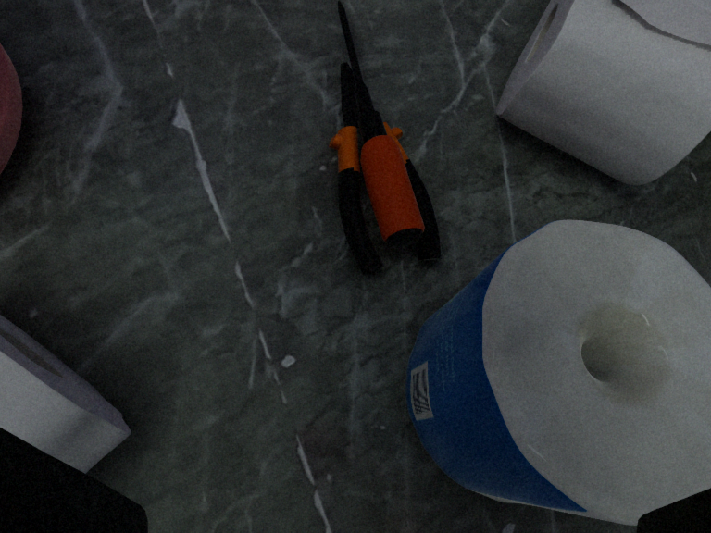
What is the distance between the camera and the paper towel roll at pixel (x=634, y=389)?
(A) 82 centimetres
(B) 29 centimetres
(C) 49 centimetres
(D) 18 centimetres
Answer: D
Please identify which of the surface at (x=527, y=277) and the long nosed pliers at pixel (x=350, y=221) is nearest the camera.
(A) the long nosed pliers at pixel (x=350, y=221)
(B) the surface at (x=527, y=277)
Answer: B
Please compute the straight-line distance between the surface at (x=700, y=20) and the long nosed pliers at pixel (x=350, y=221).
(A) 11 centimetres
(B) 21 centimetres
(C) 3 centimetres
(D) 6 centimetres
Answer: B
Range to the surface at (x=700, y=20)?
(A) 25 centimetres
(B) 41 centimetres
Answer: A
Estimate how far from the lens the surface at (x=405, y=460) is.
(A) 14 centimetres
(B) 25 centimetres
Answer: B
Find the depth of the surface at (x=597, y=18).
(A) 147 centimetres
(B) 81 centimetres
(C) 25 centimetres
(D) 45 centimetres
Answer: C
What is the Euclidean distance between the surface at (x=527, y=277) and the paper towel roll at pixel (x=634, y=389)?
(A) 6 centimetres
(B) 10 centimetres
(C) 3 centimetres
(D) 17 centimetres
Answer: A
